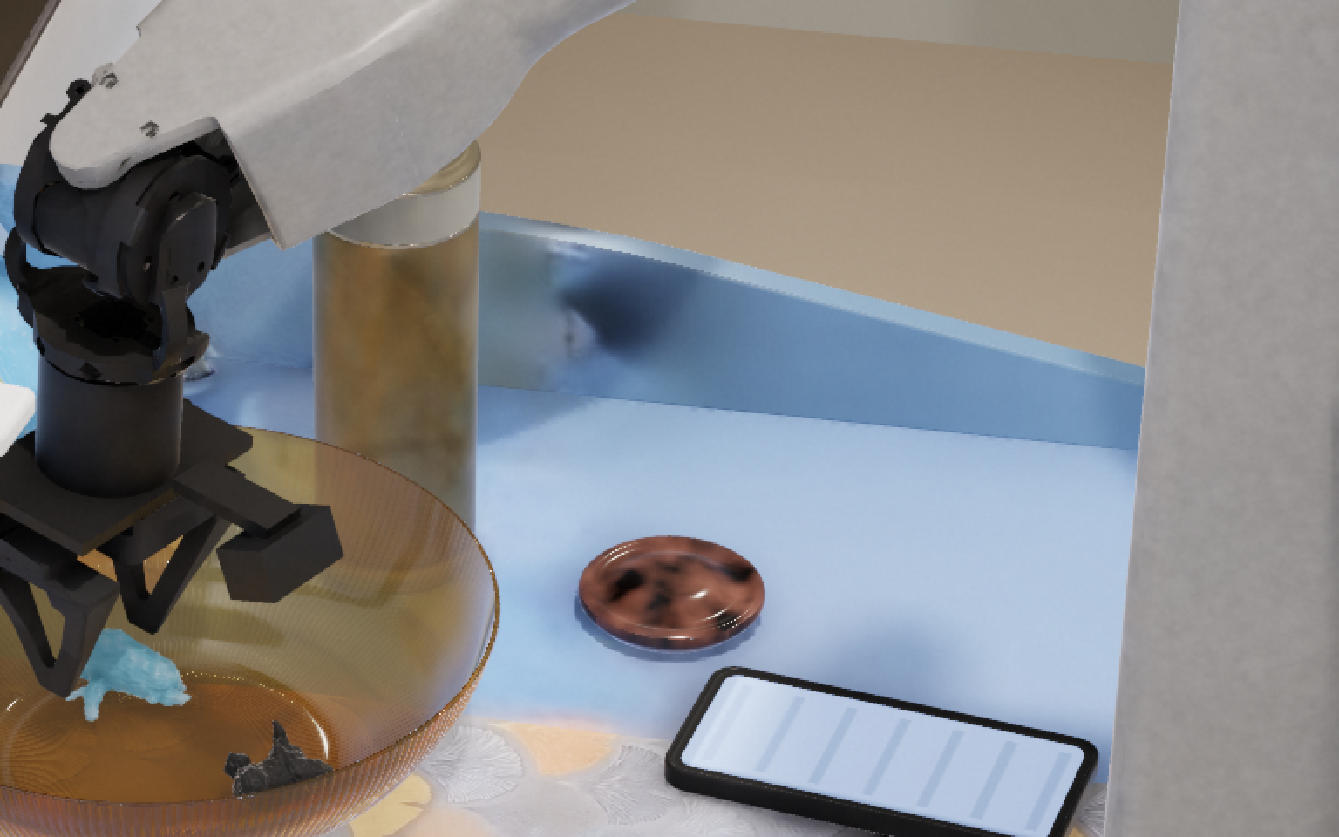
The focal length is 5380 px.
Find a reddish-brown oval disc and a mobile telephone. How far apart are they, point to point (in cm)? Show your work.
Reddish-brown oval disc: pixel (727, 595), depth ≈ 225.8 cm
Mobile telephone: pixel (734, 745), depth ≈ 217.1 cm
Difference across the image ≈ 5.8 cm
Depth difference = 225.8 − 217.1 = 8.7 cm
Distance = √(difference across the image² + depth difference²) = √(5.8² + 8.7²) = 10.5 cm
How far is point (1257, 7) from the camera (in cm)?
150.0
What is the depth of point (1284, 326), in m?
1.553
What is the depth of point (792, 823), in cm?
214.5
